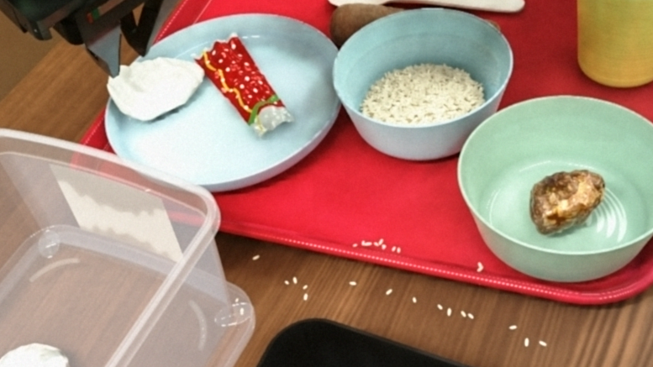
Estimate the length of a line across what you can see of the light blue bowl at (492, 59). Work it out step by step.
Physical size ≈ 12.0 cm
Edges: (364, 139), (476, 16)
Size in the image = √((476 − 364)² + (139 − 16)²) = 166 px
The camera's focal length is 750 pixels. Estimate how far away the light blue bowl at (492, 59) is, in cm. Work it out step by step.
Distance = focal length × physical size / size in the image = 750 × 12.0 / 166 = 54.2 cm
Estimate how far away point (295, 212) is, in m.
0.510
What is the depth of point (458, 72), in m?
0.548
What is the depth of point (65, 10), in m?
0.323
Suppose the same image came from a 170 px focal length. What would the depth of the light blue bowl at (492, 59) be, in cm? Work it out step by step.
Distance = focal length × physical size / size in the image = 170 × 12.0 / 166 = 12.3 cm
